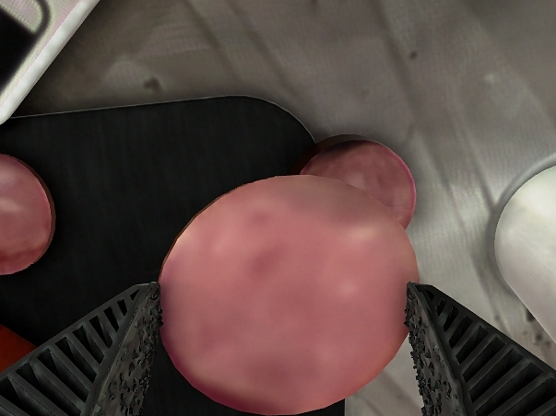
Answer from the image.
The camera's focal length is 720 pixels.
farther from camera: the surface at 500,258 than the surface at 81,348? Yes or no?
yes
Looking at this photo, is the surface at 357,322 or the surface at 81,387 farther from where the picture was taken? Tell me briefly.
My answer is the surface at 357,322.
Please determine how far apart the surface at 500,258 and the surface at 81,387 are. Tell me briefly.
approx 8.1 inches
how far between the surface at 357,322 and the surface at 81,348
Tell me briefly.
Estimated: 2.0 inches.
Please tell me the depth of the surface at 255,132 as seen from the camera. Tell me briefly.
Looks like 10.5 inches.
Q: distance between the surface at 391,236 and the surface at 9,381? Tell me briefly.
Around 2.8 inches, point to point.
